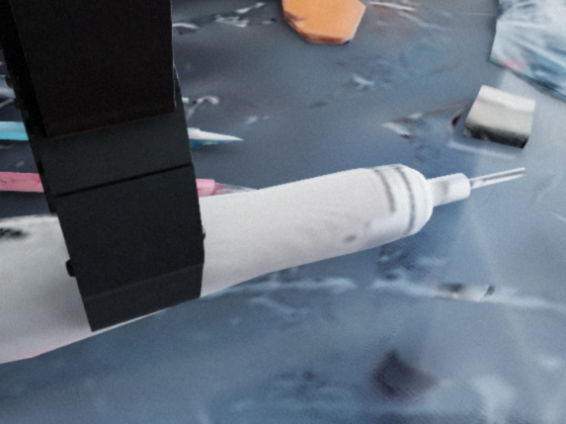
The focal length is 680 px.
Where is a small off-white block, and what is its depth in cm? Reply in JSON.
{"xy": [502, 117], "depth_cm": 33.6}
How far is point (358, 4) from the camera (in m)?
0.436
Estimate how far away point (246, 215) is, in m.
0.196
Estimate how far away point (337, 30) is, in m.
0.404
